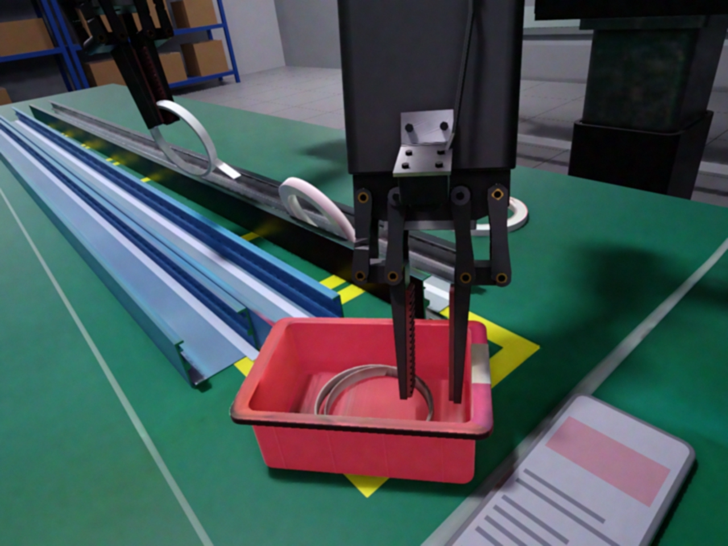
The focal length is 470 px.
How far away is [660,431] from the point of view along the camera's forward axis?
282 mm

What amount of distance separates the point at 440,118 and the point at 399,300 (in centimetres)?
10.5

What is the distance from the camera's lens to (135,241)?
1.958ft

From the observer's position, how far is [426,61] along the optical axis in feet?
0.80

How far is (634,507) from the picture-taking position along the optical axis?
0.25 m

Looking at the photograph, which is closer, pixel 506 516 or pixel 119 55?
pixel 506 516

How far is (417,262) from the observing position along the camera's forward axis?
1.581 ft

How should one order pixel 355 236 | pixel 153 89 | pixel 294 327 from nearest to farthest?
pixel 355 236
pixel 294 327
pixel 153 89

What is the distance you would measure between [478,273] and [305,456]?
151 mm

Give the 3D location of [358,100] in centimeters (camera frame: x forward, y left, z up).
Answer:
(25.5, 0.3, 9.3)

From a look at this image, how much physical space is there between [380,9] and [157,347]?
33.0 centimetres

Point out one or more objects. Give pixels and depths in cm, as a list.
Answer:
- white tape roll (295, 188): 45.7 cm
- thin ring (334, 385): 34.4 cm
- blue rail (100, 233): 65.6 cm

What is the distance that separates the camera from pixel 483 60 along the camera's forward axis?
238 millimetres

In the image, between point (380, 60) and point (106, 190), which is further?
point (106, 190)

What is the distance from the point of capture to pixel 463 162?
0.25 metres

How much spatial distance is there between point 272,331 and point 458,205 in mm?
162

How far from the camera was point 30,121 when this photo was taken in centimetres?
136.1

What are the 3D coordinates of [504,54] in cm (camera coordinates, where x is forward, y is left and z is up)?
(23.5, -7.0, 10.9)
